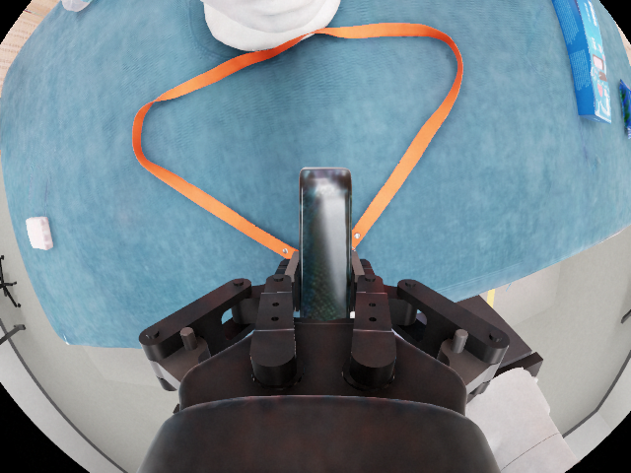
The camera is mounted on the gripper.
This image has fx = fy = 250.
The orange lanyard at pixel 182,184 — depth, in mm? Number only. 242
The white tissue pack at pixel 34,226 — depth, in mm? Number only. 249
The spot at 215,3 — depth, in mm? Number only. 83
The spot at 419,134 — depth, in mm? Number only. 217
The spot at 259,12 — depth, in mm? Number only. 88
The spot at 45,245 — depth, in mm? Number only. 260
